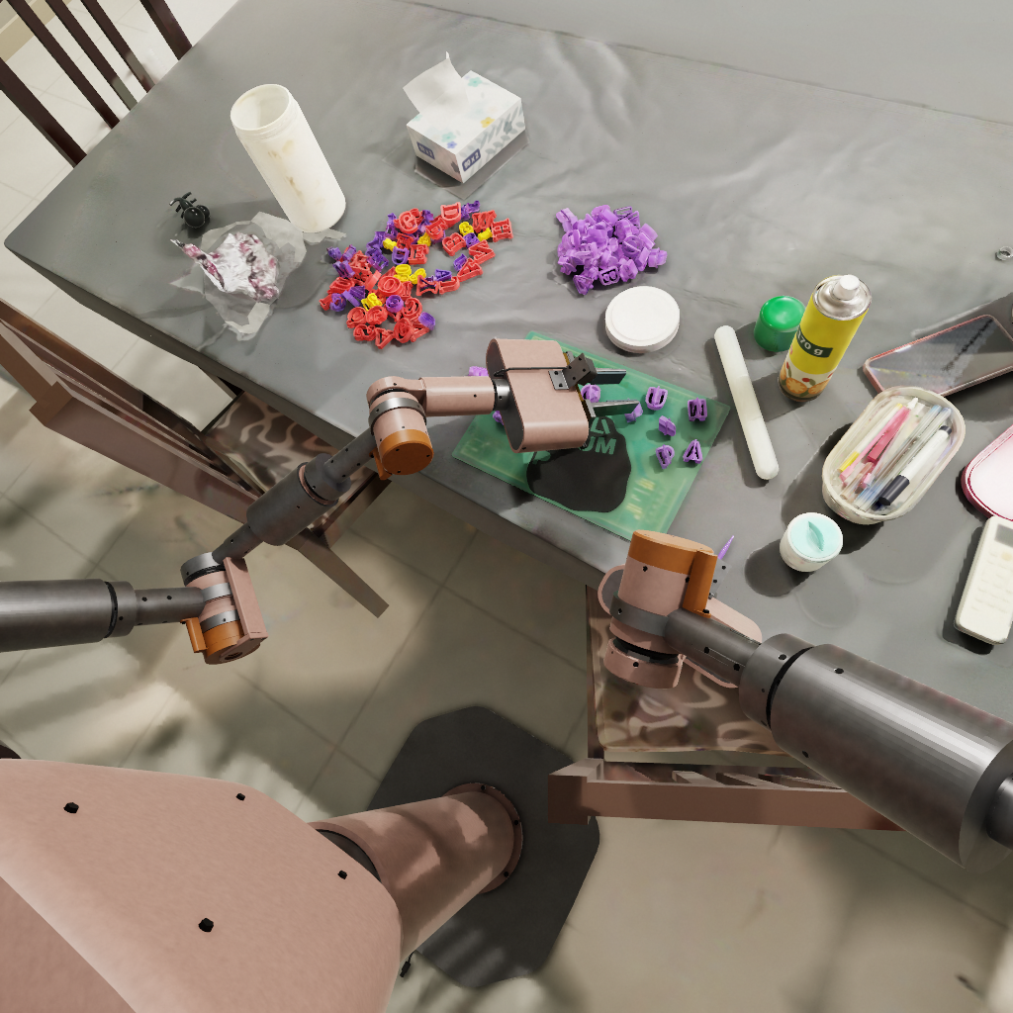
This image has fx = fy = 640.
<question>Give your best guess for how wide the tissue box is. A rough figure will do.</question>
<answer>~16 centimetres.</answer>
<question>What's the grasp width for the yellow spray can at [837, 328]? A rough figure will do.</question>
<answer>~6 centimetres.</answer>
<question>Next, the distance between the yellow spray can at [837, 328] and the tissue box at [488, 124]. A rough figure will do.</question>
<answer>~66 centimetres.</answer>
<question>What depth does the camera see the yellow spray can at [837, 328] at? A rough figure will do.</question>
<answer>~68 centimetres.</answer>
